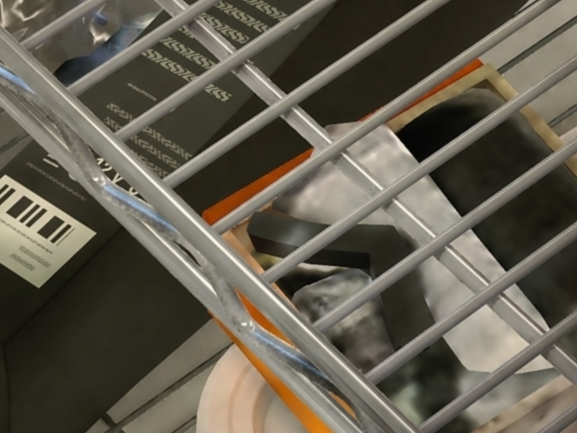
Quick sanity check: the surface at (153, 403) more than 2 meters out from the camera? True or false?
false
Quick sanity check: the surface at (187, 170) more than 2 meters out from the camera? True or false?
false
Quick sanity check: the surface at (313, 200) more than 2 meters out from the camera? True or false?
false
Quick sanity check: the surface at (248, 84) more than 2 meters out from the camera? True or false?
false
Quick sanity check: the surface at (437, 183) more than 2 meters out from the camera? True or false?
false
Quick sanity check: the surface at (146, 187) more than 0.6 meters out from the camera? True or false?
true
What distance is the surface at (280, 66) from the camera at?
approximately 1.51 meters
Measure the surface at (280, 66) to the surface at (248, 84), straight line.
approximately 0.61 meters
